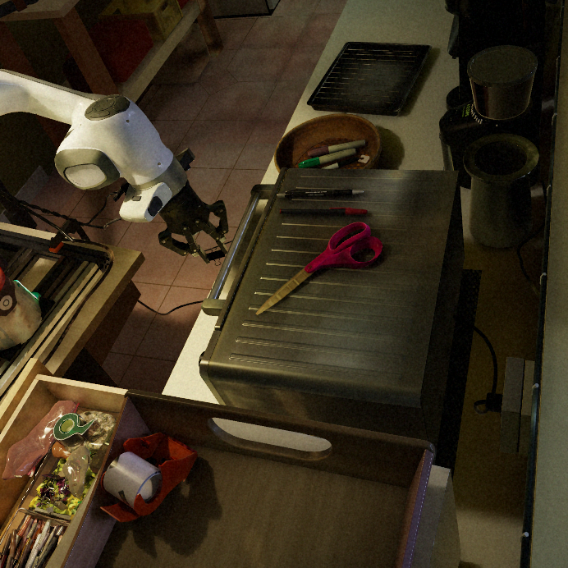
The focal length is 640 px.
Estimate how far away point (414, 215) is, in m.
0.981
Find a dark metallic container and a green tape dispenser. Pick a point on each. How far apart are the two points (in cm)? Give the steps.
Dark metallic container: at (489, 222), depth: about 119.3 cm
Green tape dispenser: at (73, 431), depth: about 130.2 cm
Difference in the image plane: about 92.1 cm
Depth difference = 130.2 - 119.3 = 10.9 cm
Distance = sqrt(difference in the image plane^2 + depth difference^2) = sqrt(92.1^2 + 10.9^2) = 92.7 cm
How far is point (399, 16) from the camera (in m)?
1.888
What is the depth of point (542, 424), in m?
0.644
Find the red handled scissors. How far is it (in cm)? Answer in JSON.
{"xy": [339, 254], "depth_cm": 94.1}
